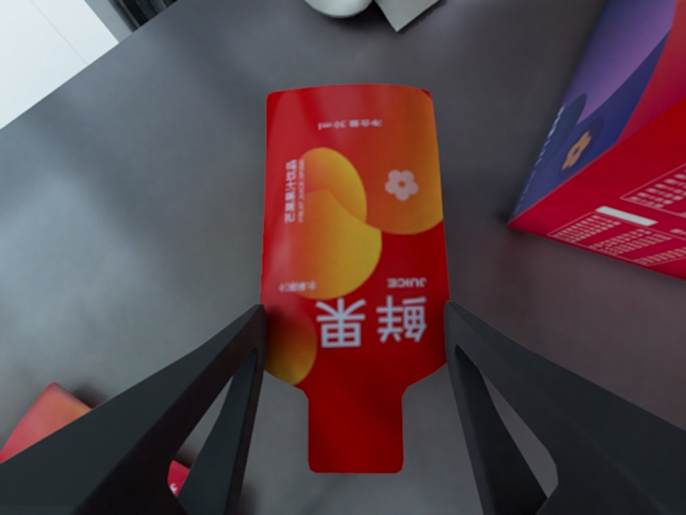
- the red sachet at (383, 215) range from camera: 11.6 cm
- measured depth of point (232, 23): 20.8 cm
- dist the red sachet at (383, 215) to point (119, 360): 15.5 cm
